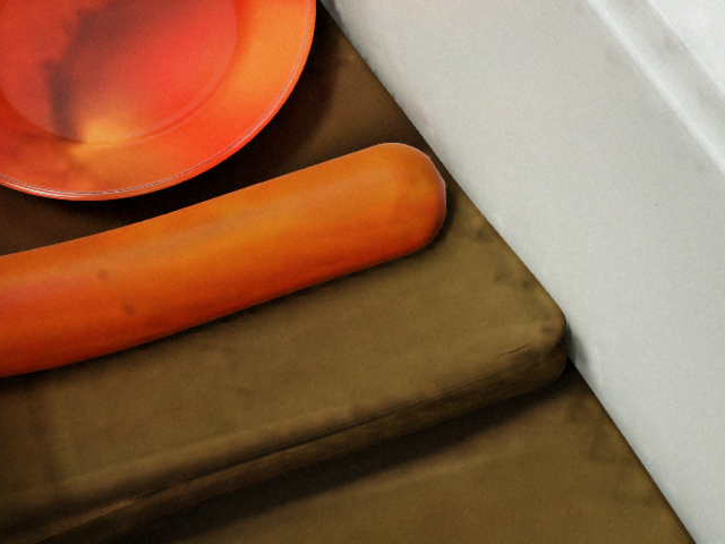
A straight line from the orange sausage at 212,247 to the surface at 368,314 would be 3.6cm long.
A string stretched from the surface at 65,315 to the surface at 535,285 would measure 9.8cm.
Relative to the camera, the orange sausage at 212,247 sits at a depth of 33.7cm.
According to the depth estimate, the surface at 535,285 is 33.7cm from the camera.
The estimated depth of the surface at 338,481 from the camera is 33.7cm.
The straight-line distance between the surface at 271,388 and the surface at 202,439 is 1.8cm.
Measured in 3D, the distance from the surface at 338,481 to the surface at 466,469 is 2.7cm.
